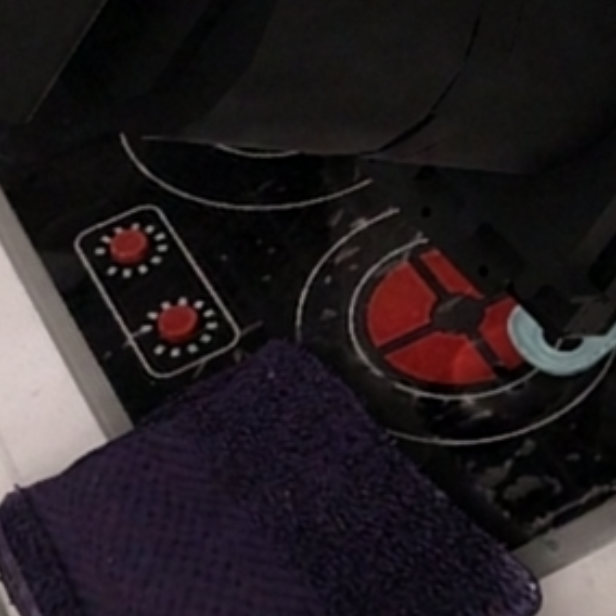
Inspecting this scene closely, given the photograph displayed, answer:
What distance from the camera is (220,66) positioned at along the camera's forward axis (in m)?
0.220

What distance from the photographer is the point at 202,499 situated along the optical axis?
0.370 meters

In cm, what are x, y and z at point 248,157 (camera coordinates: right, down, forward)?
(-1.9, -4.8, 47.9)

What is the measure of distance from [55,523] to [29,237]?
0.122 m

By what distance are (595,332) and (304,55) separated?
0.425 feet

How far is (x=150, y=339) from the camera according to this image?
432 mm

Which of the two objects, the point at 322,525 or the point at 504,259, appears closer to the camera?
the point at 504,259

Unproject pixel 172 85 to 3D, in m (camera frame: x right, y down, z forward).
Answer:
(-0.021, -0.034, 0.227)

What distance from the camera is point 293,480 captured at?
0.372 metres

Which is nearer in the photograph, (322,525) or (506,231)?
(506,231)

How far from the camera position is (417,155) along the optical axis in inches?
10.63

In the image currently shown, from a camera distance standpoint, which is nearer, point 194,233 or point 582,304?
point 582,304

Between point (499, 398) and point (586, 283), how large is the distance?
103 millimetres

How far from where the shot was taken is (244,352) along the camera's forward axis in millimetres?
425

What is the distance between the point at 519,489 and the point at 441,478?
0.066 ft

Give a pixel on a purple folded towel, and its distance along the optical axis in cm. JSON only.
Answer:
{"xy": [309, 547], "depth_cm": 35.9}

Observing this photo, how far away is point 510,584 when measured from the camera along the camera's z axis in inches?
13.72

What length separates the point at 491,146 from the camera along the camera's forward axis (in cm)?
27.6
